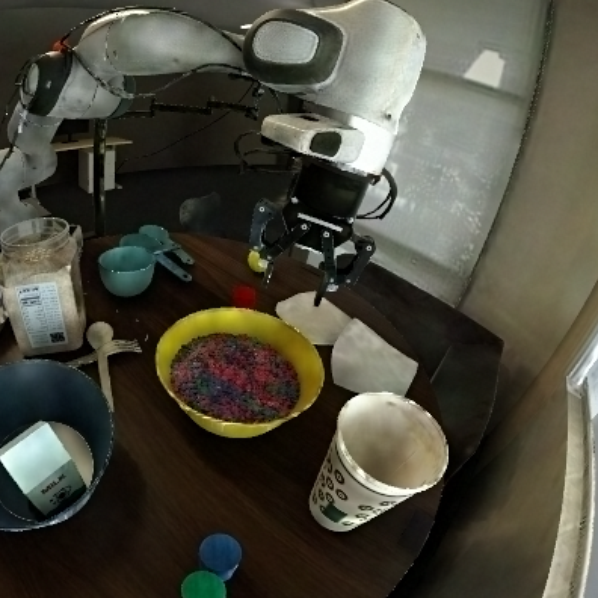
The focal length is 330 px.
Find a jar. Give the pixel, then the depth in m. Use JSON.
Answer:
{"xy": [55, 328], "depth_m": 0.321}

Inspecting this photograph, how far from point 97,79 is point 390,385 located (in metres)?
0.601

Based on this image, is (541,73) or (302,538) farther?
(541,73)

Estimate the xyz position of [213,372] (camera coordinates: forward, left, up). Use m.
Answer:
(0.347, 0.092, -0.079)

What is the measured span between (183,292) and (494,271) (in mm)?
1478

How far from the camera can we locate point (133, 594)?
0.161 m

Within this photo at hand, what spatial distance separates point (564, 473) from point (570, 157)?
1.259m

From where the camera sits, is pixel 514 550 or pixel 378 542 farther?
pixel 514 550

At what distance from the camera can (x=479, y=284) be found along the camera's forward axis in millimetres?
1516

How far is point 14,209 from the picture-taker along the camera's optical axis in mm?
543

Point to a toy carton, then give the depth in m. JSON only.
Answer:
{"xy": [29, 464], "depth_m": 0.166}

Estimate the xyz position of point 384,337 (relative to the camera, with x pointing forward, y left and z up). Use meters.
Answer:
(0.550, -0.145, -0.064)

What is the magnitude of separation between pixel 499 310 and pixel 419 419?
5.007ft

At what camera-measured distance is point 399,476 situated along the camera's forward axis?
0.257m

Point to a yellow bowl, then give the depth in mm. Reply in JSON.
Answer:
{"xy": [248, 323], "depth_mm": 408}

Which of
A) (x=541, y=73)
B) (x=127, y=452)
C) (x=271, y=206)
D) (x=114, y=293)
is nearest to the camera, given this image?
(x=127, y=452)

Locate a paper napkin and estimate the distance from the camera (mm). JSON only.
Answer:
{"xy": [369, 370], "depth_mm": 463}

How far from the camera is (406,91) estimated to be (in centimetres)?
26.2

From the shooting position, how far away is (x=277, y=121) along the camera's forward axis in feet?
0.878

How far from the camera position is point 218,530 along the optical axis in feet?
0.760

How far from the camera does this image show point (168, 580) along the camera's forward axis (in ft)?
0.592

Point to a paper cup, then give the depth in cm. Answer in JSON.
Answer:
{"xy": [372, 450], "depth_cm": 28.2}
